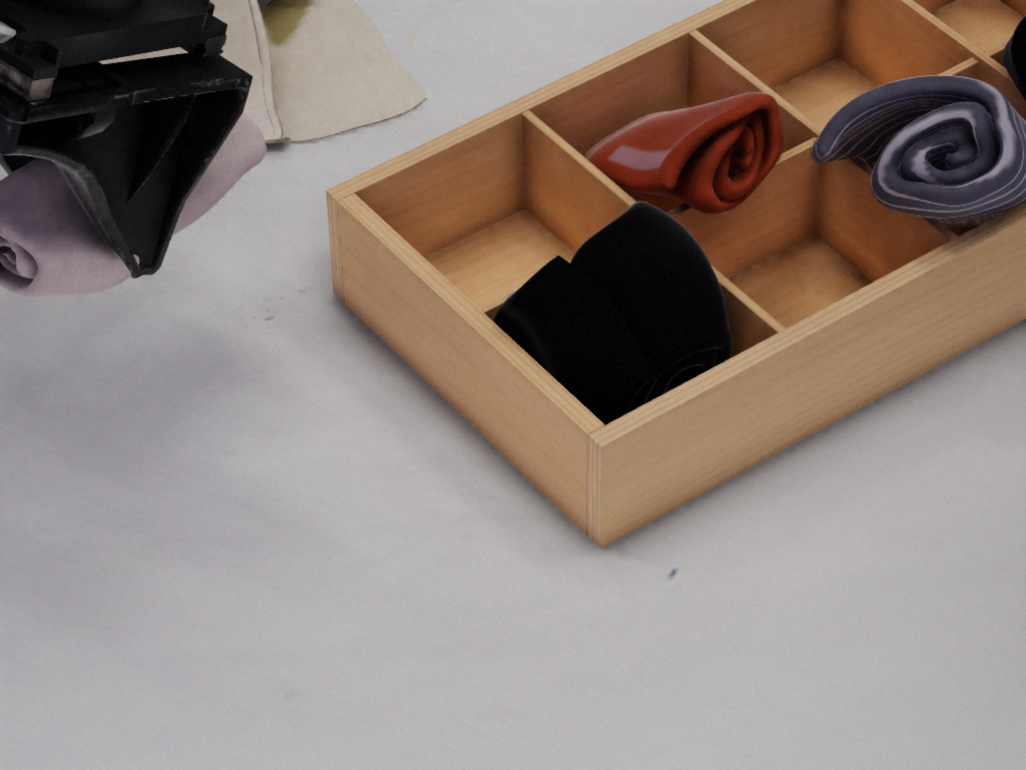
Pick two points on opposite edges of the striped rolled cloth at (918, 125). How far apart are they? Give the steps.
Physical size ≈ 4.7 cm
Endpoints: (918, 76), (918, 216)
Apparent size = 216 - 76 = 140 px
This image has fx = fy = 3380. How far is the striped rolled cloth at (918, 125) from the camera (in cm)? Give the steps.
Depth = focal length × physical size / apparent size = 3380 × 4.7 / 140 = 113.5 cm
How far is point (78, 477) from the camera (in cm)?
113.1
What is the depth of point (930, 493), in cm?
112.1
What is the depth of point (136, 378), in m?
1.167
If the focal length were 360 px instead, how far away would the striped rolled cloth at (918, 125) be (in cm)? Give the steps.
Depth = focal length × physical size / apparent size = 360 × 4.7 / 140 = 12.1 cm
